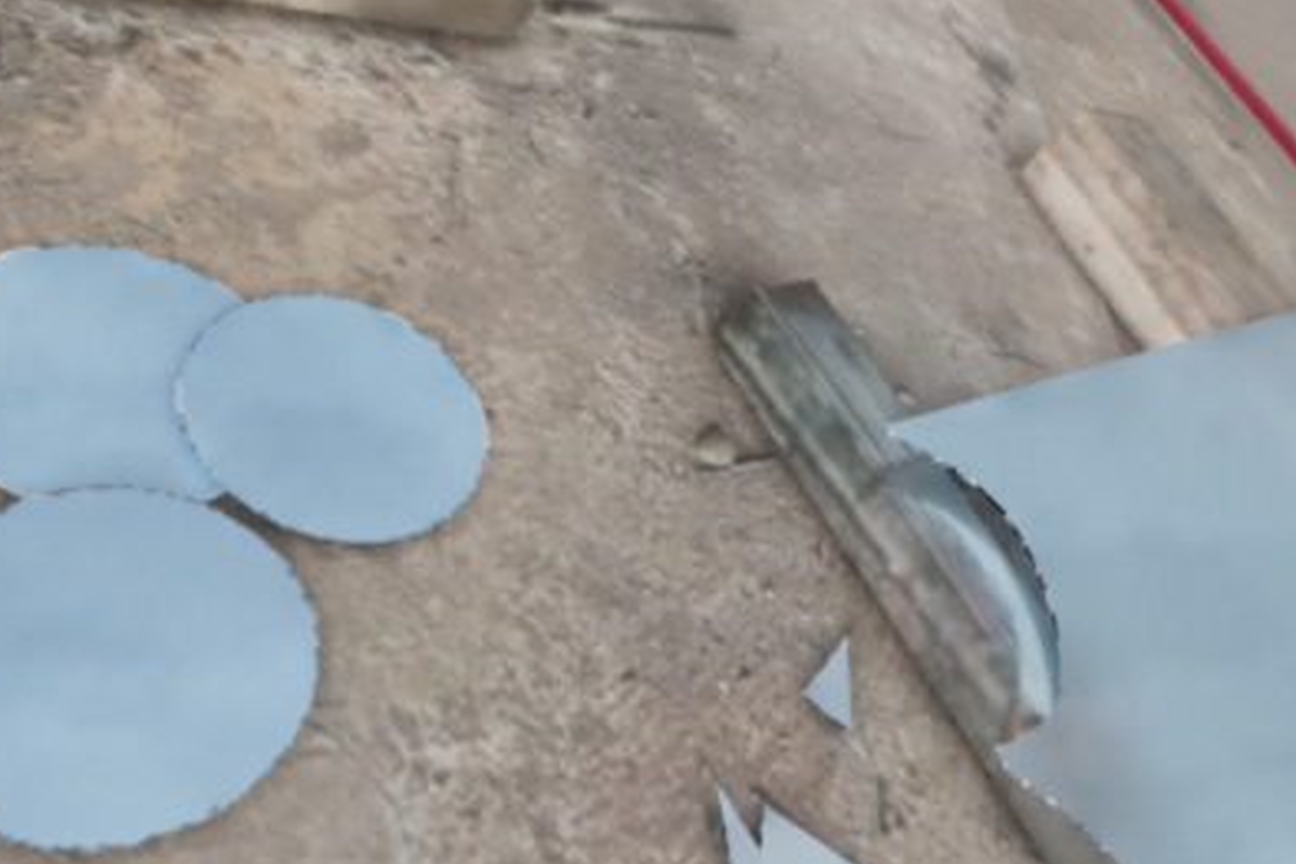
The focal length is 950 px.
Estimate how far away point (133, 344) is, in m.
0.349
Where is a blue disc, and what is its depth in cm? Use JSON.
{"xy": [44, 671], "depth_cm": 28.3}
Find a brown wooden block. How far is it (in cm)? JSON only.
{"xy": [1169, 278], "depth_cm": 76.4}
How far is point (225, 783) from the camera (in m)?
0.292
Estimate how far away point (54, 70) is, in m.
0.394
